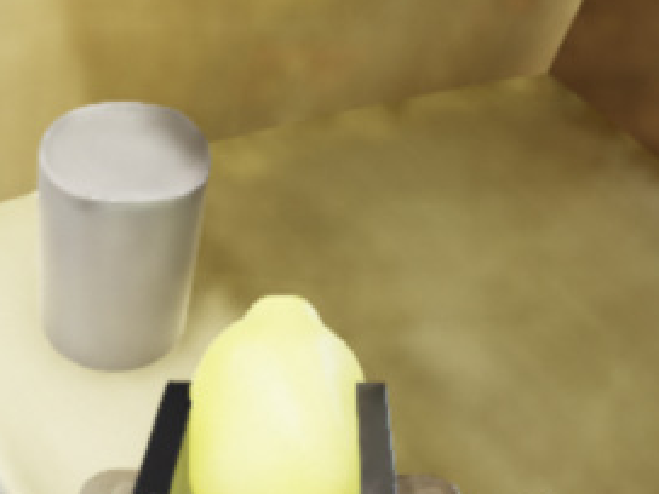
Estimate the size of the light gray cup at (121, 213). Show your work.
Real span ~ 7.3 cm
Endpoints: (114, 372), (127, 101)
Span in pixels = sqrt((127 - 114)**2 + (372 - 101)**2) = 271 px
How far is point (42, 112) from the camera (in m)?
0.215
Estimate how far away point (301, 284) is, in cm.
24.2
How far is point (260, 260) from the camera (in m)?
0.244
